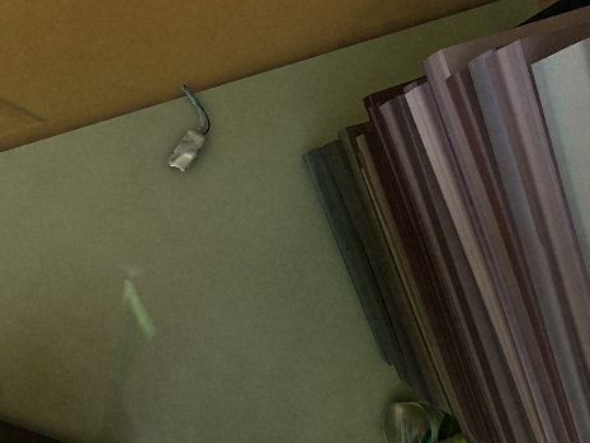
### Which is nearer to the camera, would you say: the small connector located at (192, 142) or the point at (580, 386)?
point at (580, 386)

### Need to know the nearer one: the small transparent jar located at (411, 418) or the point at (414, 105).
point at (414, 105)

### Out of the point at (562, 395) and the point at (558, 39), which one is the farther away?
point at (562, 395)

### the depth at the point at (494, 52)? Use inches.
5.9

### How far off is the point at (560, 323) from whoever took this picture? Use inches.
6.8

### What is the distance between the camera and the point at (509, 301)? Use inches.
7.9

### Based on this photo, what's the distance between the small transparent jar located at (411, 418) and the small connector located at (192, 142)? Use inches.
16.2

